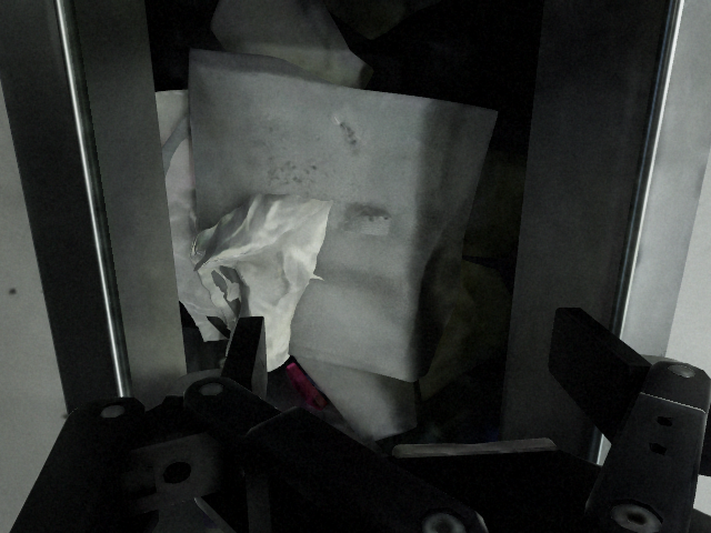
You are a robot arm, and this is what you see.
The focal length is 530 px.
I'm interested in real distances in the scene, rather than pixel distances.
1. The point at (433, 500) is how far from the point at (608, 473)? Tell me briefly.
Approximately 27 millimeters.
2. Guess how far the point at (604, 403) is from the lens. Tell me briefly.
Maybe 134 millimeters.
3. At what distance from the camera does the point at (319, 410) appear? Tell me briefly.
It's 399 millimeters away.
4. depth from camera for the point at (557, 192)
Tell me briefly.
The camera is 203 millimeters from the point at (557, 192).
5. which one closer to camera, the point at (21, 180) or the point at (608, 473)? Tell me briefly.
Looks like the point at (608, 473).
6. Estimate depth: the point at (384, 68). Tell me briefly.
437 millimeters from the camera.
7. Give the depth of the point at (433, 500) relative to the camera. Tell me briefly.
That's 74 millimeters.
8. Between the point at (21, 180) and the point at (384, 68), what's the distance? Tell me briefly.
It's about 351 millimeters.
